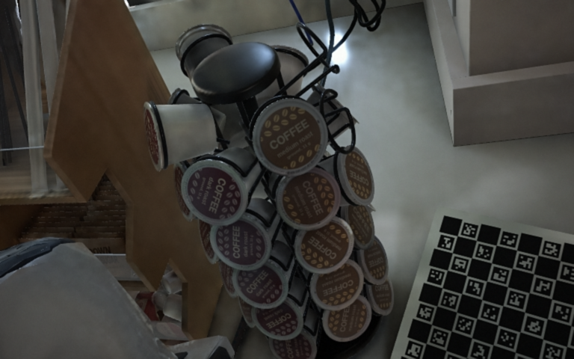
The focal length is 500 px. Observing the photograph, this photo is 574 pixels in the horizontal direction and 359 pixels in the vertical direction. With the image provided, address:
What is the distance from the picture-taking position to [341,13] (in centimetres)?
105.1

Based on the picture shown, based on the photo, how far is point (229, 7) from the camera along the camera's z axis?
3.488 ft

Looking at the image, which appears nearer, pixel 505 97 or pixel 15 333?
pixel 15 333

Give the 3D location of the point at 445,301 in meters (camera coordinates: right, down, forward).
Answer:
(0.164, 0.126, 0.524)

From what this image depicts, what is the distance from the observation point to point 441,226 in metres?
0.560

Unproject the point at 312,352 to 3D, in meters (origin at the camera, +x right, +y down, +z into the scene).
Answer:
(0.026, 0.172, 0.502)

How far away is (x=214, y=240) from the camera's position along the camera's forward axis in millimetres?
394

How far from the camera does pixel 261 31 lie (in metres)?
1.096

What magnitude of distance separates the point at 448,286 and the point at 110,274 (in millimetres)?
359

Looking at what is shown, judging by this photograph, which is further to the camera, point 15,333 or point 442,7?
point 442,7

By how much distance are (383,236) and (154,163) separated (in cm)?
35.9

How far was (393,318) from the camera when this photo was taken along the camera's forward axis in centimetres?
56.4

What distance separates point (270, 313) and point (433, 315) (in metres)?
0.176

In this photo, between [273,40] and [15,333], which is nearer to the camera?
[15,333]

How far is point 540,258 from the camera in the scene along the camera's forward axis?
50.8cm

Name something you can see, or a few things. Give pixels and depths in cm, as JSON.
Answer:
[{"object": "coffee pod carousel", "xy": [214, 78], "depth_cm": 35.4}]

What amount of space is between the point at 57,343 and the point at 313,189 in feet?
0.614

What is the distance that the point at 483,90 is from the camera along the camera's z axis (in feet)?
2.132
